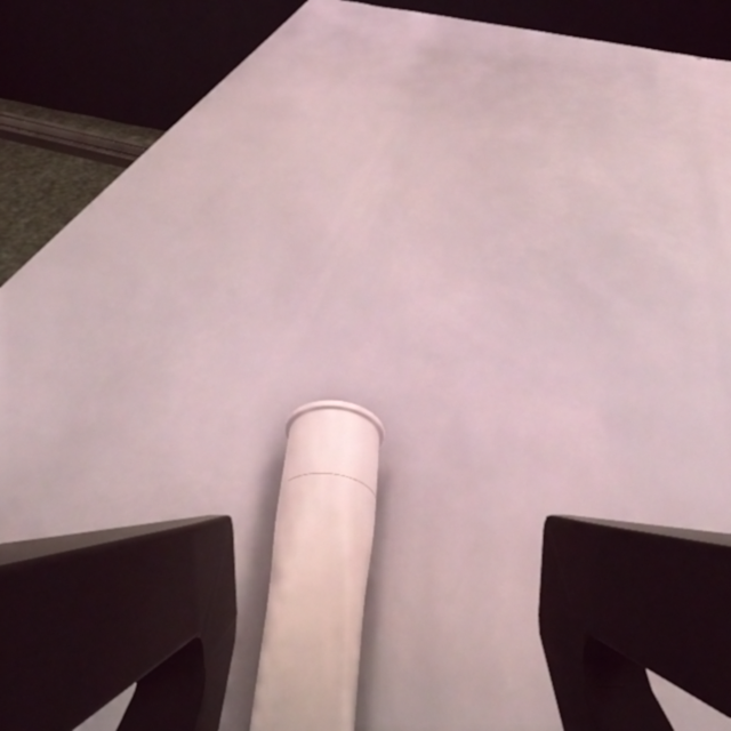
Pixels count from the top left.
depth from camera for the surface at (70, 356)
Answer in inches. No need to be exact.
Approximately 8 in.
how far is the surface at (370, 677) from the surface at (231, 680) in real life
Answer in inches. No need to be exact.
~1 in
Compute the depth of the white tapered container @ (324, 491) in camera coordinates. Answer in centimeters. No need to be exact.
It's about 14 cm away.
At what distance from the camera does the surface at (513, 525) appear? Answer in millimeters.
Maybe 168 mm.
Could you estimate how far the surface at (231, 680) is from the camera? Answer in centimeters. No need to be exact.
Around 14 cm.
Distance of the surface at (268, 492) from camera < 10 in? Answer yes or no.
yes
